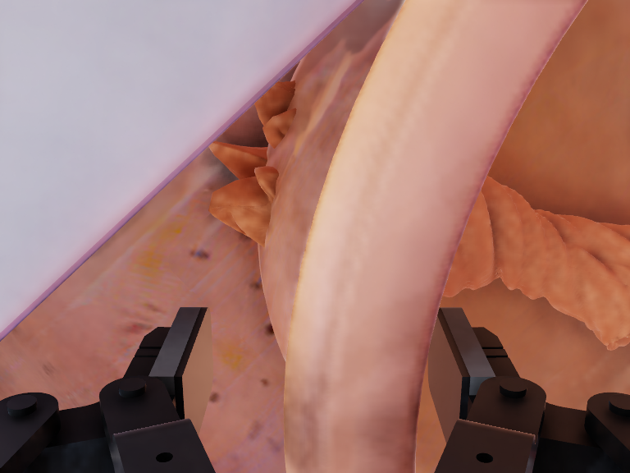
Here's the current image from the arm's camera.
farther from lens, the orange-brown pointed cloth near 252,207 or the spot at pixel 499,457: The orange-brown pointed cloth near 252,207.
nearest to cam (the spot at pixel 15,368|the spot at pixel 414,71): The spot at pixel 414,71.
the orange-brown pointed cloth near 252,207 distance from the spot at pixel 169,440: 14.1 centimeters.
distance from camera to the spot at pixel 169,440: 11.4 centimeters.
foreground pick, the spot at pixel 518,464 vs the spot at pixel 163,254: The spot at pixel 518,464.
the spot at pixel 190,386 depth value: 15.5 centimeters.
